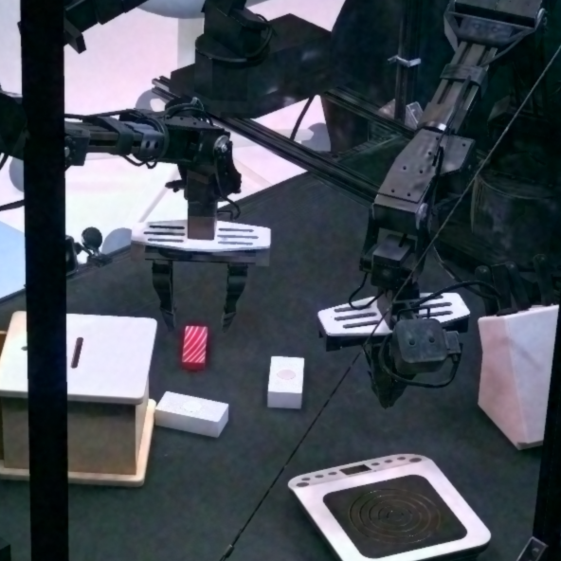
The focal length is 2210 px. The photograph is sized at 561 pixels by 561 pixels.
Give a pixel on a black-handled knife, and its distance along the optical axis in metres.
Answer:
(547, 287), 2.306 metres

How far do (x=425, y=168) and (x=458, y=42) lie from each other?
19.3 centimetres

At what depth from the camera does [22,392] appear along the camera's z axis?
2172mm

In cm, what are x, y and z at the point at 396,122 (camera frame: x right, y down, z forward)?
(15.4, -21.0, 293.5)

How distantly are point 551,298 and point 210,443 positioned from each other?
0.386m

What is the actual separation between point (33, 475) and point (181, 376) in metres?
0.852

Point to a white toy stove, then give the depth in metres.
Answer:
(368, 517), 2.139 metres

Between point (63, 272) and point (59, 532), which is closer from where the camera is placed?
point (63, 272)

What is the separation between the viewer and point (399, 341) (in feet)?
6.931

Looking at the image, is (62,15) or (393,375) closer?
(62,15)

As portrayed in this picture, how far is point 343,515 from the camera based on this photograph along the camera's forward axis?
2.142 meters

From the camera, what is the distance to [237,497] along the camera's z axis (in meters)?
2.217

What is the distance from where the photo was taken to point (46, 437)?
153.0cm

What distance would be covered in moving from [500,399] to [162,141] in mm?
449

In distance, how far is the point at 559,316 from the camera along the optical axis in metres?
1.975

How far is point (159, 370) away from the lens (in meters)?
2.414

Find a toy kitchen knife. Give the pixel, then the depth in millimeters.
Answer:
(514,272), 2299 millimeters

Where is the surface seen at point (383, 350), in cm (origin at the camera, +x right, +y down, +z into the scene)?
(9.9, 6.7, 212.0)

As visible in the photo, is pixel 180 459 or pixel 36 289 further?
pixel 180 459

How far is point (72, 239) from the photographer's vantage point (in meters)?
2.564
